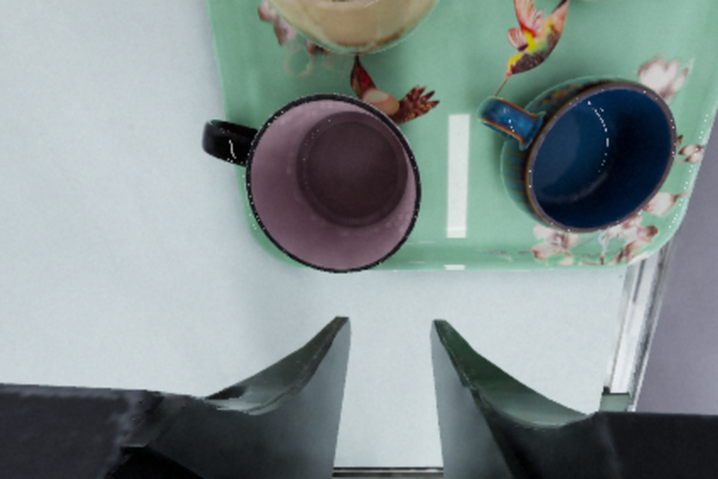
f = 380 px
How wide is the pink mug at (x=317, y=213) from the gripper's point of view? 8.7 centimetres
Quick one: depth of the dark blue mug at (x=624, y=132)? 24.0 centimetres
